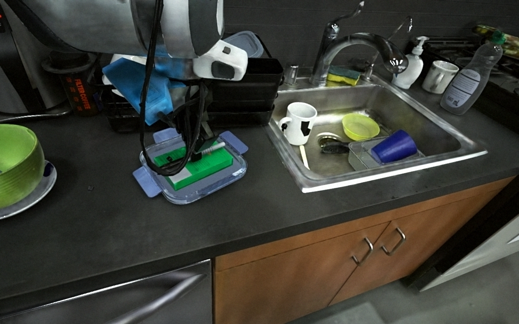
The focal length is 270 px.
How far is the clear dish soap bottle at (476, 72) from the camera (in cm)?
72.7
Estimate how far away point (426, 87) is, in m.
0.941
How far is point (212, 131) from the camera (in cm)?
42.4
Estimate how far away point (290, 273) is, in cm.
68.4
